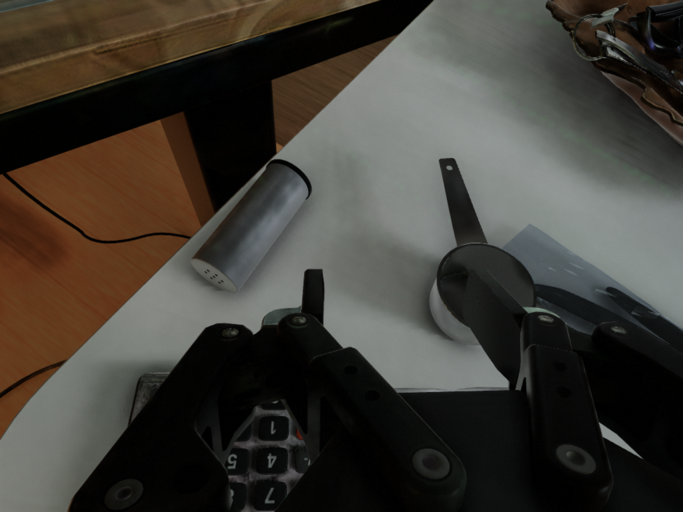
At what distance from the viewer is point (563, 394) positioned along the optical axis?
85 millimetres

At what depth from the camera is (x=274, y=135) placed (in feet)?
1.74

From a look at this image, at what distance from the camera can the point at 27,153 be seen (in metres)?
0.36

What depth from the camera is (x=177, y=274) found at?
252 mm

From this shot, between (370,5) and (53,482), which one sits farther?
(370,5)

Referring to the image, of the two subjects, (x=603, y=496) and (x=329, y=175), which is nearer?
(x=603, y=496)

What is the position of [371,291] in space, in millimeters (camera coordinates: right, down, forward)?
(18, 22, 256)

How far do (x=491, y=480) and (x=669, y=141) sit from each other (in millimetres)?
386

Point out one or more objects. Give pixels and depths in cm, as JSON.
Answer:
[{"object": "salt shaker", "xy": [249, 245], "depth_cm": 23.3}]

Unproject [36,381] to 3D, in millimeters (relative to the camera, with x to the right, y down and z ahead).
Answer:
(-647, 267, 887)

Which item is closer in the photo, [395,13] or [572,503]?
[572,503]

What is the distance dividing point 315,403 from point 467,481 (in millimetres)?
37

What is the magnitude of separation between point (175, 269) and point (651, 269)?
0.31 m

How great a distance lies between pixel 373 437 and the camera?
0.07m

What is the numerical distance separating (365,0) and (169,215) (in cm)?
85.8

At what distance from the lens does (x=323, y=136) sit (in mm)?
317

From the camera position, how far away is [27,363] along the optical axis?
0.90m

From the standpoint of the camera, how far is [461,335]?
232 mm
